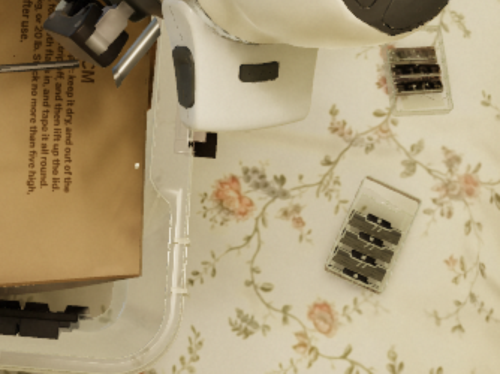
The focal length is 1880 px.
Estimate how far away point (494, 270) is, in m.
1.365
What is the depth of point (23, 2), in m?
1.159
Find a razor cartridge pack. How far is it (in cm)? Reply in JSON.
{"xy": [383, 234], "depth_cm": 135.5}
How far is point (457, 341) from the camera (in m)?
1.343
